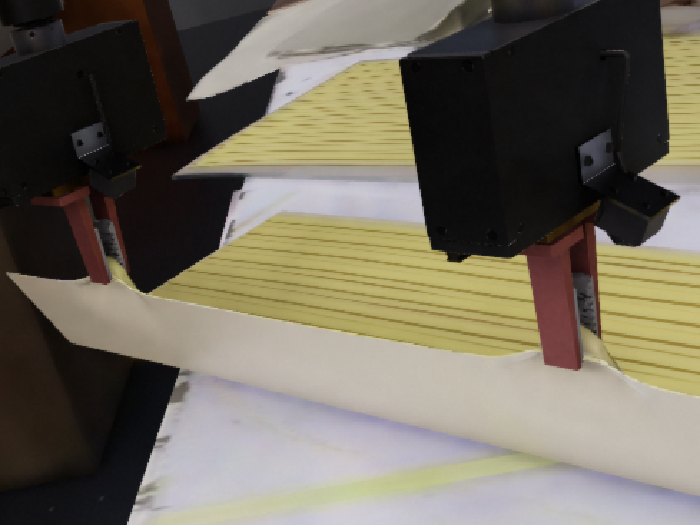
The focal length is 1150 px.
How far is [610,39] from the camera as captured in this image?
536mm

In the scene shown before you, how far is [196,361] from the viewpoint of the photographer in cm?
85.2

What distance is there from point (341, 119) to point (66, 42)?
0.63 metres

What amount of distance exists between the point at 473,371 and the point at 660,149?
15.0 centimetres

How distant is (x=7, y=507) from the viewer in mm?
2242

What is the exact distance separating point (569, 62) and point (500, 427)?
23.7cm

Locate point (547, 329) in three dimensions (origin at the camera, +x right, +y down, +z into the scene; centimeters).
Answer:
(9.6, 3.3, 57.4)

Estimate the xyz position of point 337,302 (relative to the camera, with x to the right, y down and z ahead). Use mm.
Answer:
(-11, 32, 921)

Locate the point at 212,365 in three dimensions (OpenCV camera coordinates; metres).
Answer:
(-0.101, 0.076, 0.841)

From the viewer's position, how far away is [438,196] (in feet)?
1.67

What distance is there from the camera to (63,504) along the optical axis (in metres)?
2.21

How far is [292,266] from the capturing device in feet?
3.32

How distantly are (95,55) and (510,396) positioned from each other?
0.38m

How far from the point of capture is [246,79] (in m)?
1.78

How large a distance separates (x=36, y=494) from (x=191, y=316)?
1623mm

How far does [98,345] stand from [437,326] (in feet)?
0.96

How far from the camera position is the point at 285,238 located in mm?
1080

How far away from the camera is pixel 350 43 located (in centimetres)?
172.5
